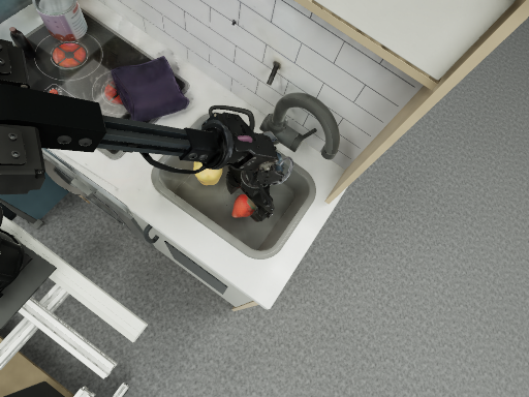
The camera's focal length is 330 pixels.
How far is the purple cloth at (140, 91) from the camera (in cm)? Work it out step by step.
True size: about 9.5 cm
Opposite edges: (120, 98), (175, 80)
Size in pixels = sqrt((175 - 120)^2 + (98 - 80)^2) = 58 px
Depth = focal length * true size / size in pixels = 330 * 9.5 / 58 = 54.1 cm
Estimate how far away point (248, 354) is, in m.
1.03
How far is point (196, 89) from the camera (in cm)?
58.9
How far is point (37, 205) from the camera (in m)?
1.01
